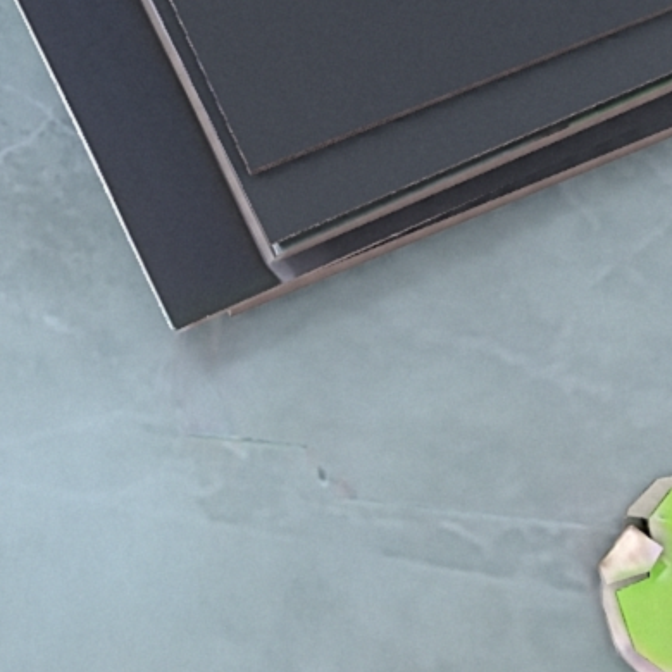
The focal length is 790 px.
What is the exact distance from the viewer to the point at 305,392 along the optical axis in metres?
0.552

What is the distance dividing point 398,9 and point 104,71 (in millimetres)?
184

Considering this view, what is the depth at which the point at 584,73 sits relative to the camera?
51.1 centimetres

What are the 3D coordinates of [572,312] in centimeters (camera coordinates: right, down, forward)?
(17.0, -1.4, 59.4)

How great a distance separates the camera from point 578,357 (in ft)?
1.923

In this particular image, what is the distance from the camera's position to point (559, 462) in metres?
0.566

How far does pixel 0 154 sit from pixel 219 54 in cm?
19.4

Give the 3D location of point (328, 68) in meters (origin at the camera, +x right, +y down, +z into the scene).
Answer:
(-0.006, -0.153, 0.481)

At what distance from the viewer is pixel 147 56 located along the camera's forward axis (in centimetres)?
51.5

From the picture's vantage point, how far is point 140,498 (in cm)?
51.8

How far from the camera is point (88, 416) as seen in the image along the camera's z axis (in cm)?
52.7

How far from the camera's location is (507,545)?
1.793 feet

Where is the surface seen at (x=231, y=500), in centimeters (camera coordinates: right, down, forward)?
(-7.1, 11.2, 52.7)

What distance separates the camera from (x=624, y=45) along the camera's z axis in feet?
1.703

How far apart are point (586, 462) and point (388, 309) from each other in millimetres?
177
